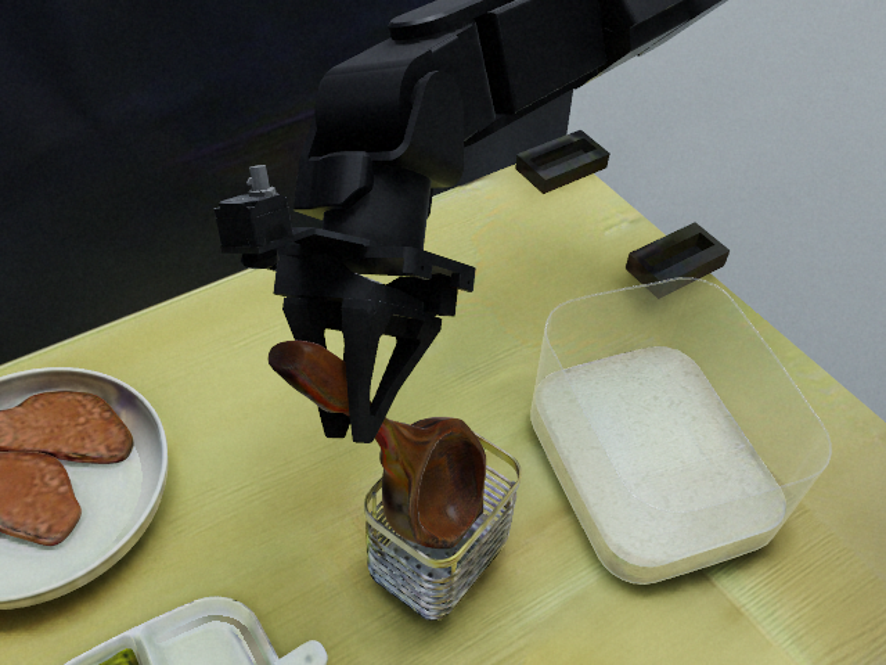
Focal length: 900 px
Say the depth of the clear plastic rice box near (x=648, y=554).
62.4 cm
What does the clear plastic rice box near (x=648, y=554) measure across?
18.8 cm
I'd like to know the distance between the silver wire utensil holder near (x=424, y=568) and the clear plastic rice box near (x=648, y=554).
16.1 cm
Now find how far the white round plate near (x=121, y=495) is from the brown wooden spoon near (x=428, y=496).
25.6 cm
